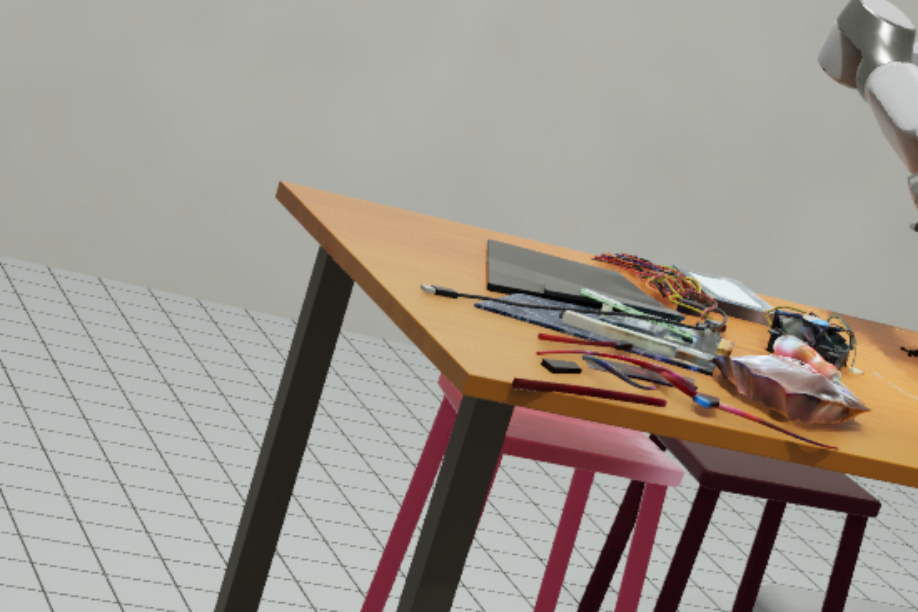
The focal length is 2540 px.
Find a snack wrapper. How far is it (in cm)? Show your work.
Location: (786, 382)
Endpoints: (726, 355), (851, 418)
Size in pixels = √((851 - 726)² + (418 - 355)²) = 140 px
True size ≈ 14.8 cm
Distance from the camera = focal length · true size / size in pixels = 2540 · 14.8 / 140 = 268.5 cm
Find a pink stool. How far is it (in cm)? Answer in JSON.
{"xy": [569, 441], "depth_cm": 332.6}
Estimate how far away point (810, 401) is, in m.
2.603
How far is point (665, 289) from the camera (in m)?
3.025
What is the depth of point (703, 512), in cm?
344.1
